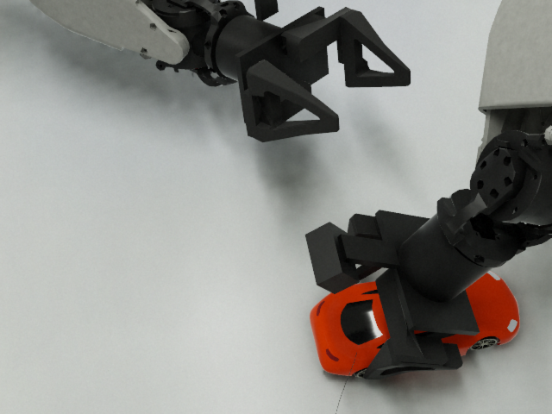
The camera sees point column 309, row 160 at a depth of 846 mm.
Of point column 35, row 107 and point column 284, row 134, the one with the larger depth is point column 35, row 107.
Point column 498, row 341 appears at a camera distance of 736 mm.
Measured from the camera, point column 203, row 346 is 748 mm away.
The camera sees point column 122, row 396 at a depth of 728 mm.
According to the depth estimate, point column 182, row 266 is 791 mm from the camera.
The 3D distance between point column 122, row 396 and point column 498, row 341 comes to 320 mm.
